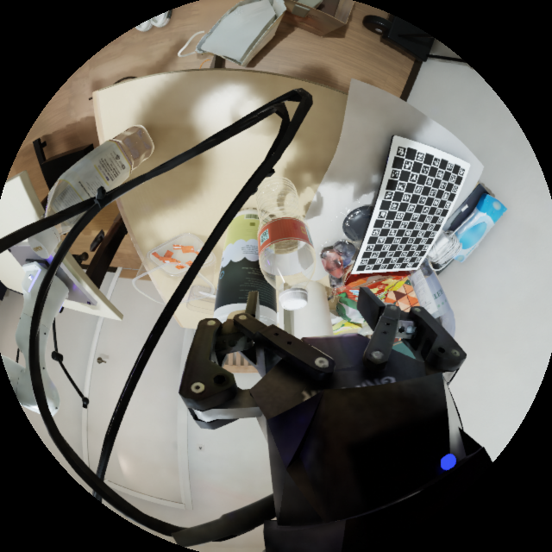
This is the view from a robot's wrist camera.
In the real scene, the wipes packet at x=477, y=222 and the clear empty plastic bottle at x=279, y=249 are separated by 509 mm, point to point.
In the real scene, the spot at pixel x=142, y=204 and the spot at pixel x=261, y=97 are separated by 275 mm, point to point.
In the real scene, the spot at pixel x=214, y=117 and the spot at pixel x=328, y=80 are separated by 842 mm, point to point.
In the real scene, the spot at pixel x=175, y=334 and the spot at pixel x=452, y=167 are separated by 1767 mm, point to point.
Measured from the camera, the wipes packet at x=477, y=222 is 289 mm away.
